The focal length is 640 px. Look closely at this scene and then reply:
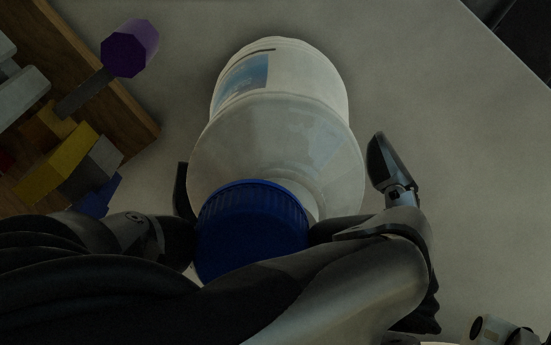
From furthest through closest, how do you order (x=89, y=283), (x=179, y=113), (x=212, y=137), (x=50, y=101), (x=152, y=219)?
(x=179, y=113) → (x=50, y=101) → (x=212, y=137) → (x=152, y=219) → (x=89, y=283)

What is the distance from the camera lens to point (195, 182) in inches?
8.71

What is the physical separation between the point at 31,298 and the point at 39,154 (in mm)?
273

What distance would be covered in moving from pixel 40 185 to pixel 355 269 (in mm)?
202

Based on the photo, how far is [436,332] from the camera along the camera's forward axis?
0.248 metres

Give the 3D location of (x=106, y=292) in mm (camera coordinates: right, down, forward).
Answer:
(-21, 15, 78)

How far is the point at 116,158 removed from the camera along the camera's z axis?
299 millimetres

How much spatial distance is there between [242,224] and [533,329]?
29.1cm

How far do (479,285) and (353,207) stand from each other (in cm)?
18.0

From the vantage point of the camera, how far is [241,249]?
6.32 inches

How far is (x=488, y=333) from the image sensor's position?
266 millimetres

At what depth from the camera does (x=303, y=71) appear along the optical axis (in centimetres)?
26.0

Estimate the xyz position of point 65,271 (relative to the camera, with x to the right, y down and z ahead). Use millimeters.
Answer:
(-24, 11, 72)

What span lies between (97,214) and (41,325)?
0.197m

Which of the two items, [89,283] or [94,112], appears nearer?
[89,283]

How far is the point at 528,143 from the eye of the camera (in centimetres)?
33.3

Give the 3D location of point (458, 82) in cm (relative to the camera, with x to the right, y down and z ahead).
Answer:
(9.2, -4.5, 32.1)

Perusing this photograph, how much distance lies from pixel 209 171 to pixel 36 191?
0.091 meters

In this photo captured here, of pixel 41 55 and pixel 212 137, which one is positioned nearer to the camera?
pixel 212 137

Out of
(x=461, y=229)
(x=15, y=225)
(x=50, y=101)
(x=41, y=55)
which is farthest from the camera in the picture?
(x=461, y=229)

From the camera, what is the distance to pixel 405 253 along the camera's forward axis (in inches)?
3.98

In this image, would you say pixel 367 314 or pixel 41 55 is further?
pixel 41 55

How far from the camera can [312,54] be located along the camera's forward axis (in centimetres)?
28.3
